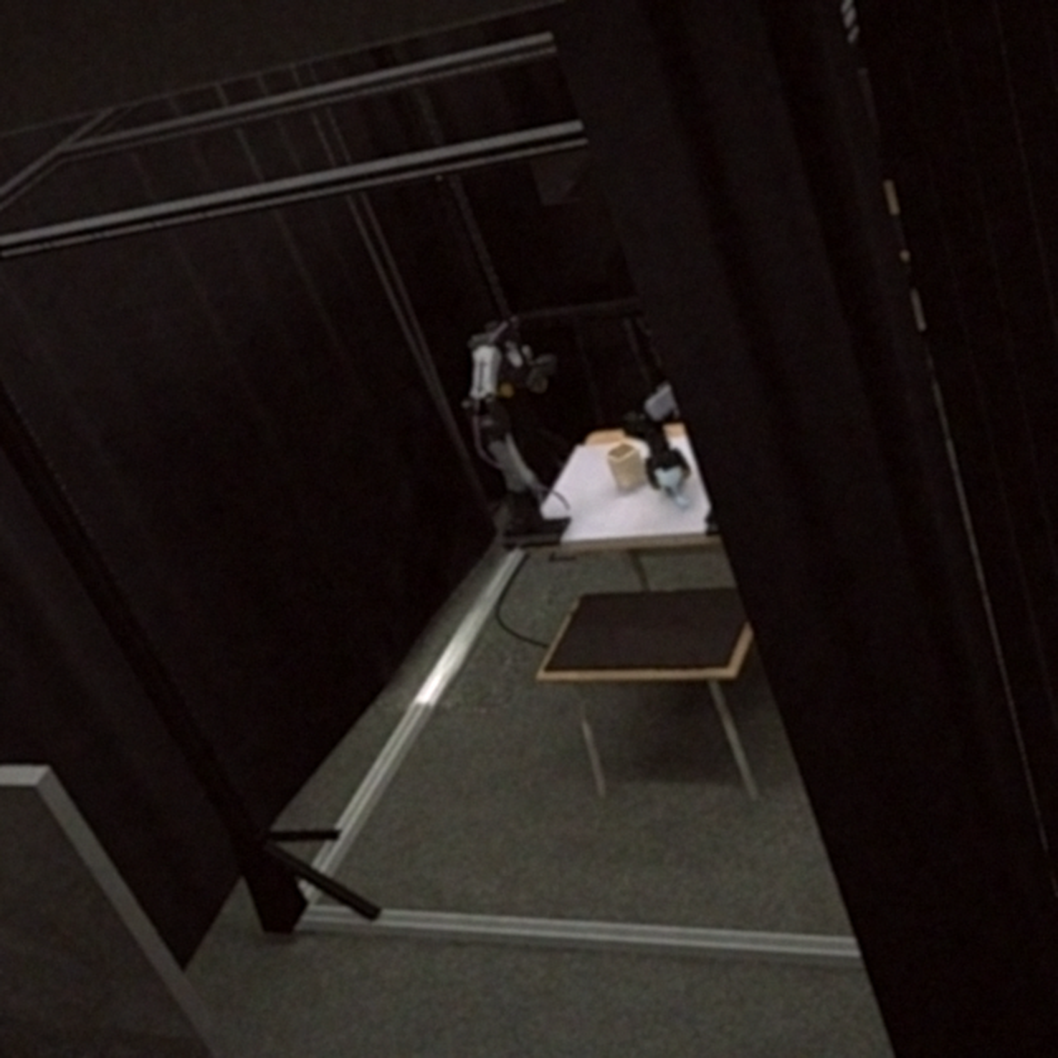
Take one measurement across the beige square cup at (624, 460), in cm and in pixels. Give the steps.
True span ≈ 13.7 cm
Edge pixels: (618, 443), (634, 487)
Span in pixels = √((634 - 618)² + (487 - 443)²) = 47 px
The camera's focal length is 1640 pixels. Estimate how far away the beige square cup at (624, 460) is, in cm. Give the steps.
Depth = focal length · true span / span in pixels = 1640 · 13.7 / 47 = 478.0 cm
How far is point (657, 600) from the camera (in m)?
4.586
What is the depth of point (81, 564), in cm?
400.8
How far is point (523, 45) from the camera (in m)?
3.382
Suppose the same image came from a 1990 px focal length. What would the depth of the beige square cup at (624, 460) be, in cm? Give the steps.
Depth = focal length · true span / span in pixels = 1990 · 13.7 / 47 = 580.1 cm
